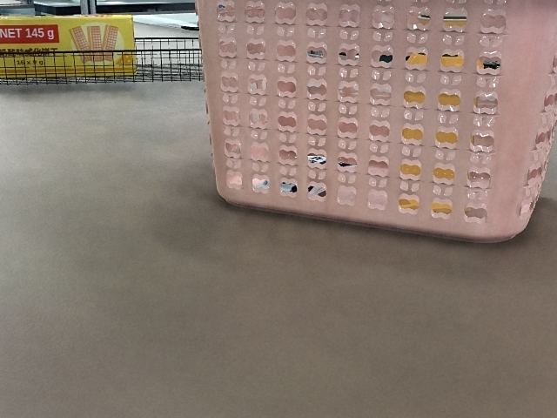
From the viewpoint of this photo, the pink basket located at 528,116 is 45.7 cm away.
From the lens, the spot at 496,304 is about 40.8 cm away.
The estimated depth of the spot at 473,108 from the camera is 45.6 cm.
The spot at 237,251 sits 47.9 cm from the camera.
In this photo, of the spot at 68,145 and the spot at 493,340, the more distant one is the spot at 68,145.
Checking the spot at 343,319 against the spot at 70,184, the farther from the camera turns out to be the spot at 70,184.
